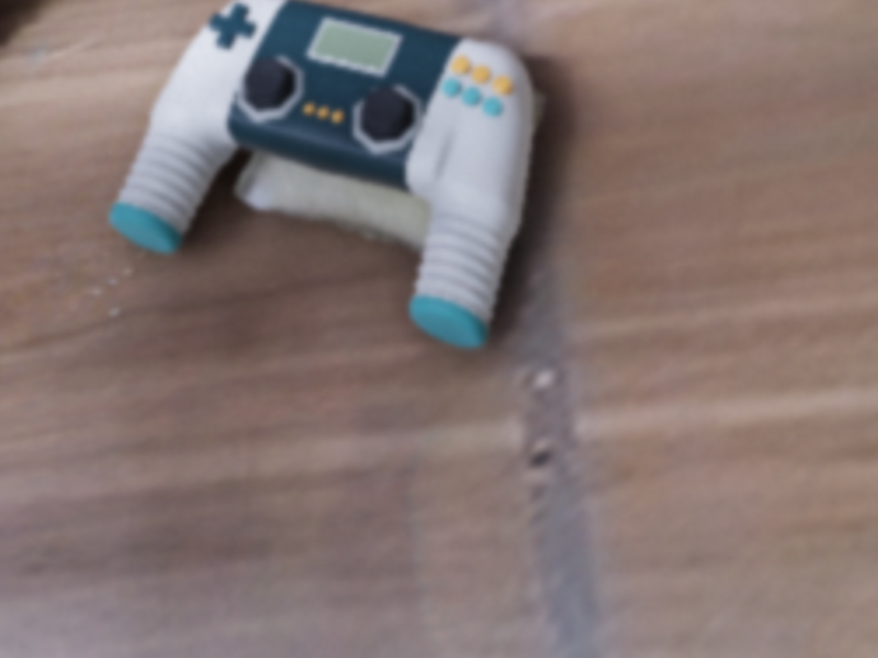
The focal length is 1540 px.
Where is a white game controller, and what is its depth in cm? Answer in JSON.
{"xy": [463, 152], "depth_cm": 56.0}
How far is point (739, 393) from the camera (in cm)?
53.8
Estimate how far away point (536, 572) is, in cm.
53.0
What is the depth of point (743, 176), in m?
0.572
